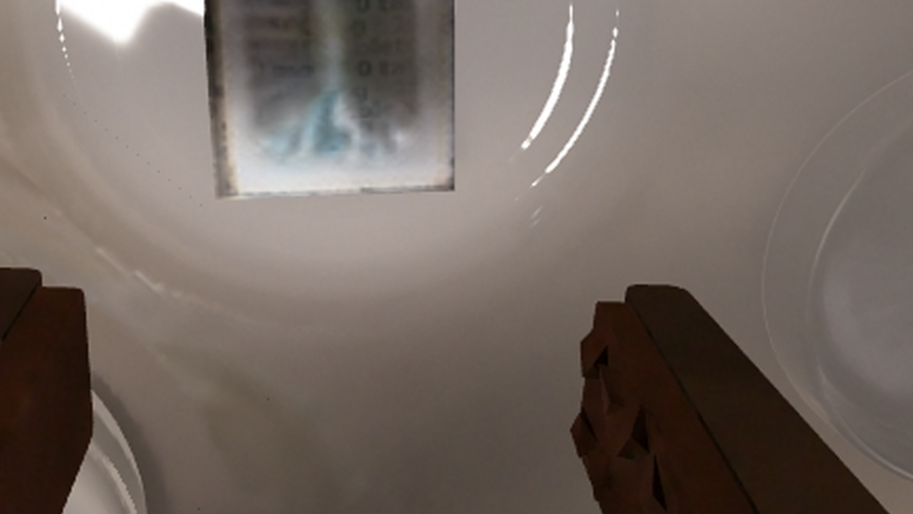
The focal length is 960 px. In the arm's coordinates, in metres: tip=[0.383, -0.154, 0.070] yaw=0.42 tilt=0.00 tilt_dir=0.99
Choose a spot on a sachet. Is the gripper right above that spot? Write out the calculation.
Sachet: pixel (343, 83)
Spot straight below the gripper: (332, 99)
Offset right in the image ≈ 0.001 m
Offset up in the image ≈ 0.003 m
Image right, in the arm's axes = (cos(yaw), sin(yaw)) = (cos(0.42), sin(0.42)) = (0.913, 0.408)
Image up, in the arm's axes = (-sin(yaw), cos(yaw)) = (-0.408, 0.913)
Move = offset right * image right + offset up * image up = 0.001 * (0.913, 0.408) + 0.003 * (-0.408, 0.913) = (0.000, 0.003) m
Target = tip + move = (0.383, -0.154) + (0.000, 0.003) = (0.383, -0.151) m
Distance to move = sqrt(0.000^2 + 0.003^2) = 0.003 m
Lined up (within 0.02 m)? 0.003 < 0.02, so yes
